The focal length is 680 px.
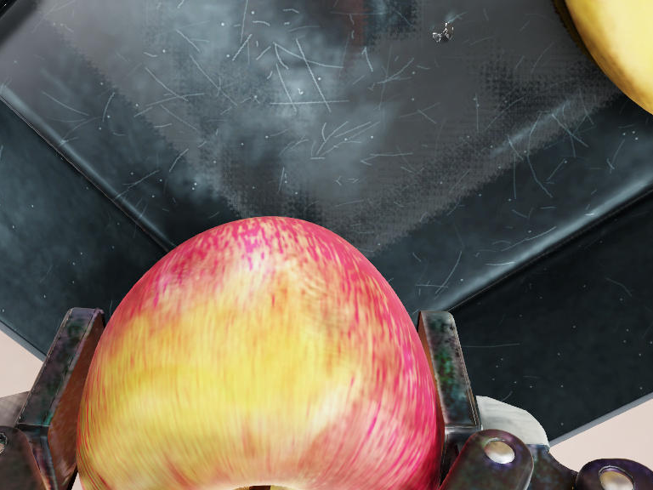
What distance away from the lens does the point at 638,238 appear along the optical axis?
0.931 feet

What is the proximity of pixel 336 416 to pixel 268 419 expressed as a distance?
11mm

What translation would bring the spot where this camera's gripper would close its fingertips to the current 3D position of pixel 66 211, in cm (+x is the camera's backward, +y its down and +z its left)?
(-10.3, -3.2, 9.0)

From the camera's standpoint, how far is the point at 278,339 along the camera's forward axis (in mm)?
116

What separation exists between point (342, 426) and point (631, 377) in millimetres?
167

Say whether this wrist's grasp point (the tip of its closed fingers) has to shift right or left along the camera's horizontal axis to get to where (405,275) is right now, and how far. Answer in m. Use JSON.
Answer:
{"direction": "right", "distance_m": 0.051}

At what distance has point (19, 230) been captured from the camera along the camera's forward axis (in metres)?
0.25

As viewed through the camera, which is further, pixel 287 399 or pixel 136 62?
pixel 136 62

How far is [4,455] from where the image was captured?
114 mm

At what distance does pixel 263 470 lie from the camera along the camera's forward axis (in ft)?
0.36

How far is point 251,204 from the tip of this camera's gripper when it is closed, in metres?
0.14

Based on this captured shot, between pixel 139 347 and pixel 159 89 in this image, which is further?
pixel 159 89

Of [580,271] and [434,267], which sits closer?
[580,271]

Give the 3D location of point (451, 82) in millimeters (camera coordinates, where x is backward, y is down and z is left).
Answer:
(-272, -64, -50)

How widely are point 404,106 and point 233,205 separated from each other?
0.09 metres

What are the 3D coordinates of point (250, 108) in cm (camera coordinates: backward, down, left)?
(-27.7, -5.6, 3.1)

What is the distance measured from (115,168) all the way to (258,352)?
202 millimetres

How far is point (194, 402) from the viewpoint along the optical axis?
0.11 meters

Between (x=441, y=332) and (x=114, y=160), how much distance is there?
19.0 cm

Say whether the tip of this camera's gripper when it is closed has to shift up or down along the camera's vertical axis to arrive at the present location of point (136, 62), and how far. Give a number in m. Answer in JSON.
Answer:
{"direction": "up", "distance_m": 0.091}

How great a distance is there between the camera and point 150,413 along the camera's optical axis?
0.367 ft

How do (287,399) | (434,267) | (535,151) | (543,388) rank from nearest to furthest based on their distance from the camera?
(287,399) → (543,388) → (535,151) → (434,267)

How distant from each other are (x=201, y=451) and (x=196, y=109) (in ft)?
0.64

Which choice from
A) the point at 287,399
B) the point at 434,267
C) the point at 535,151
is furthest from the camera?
the point at 434,267

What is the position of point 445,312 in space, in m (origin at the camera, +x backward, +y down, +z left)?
(-0.155, 0.015, -0.027)

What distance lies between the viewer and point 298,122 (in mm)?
281

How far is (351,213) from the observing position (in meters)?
0.30
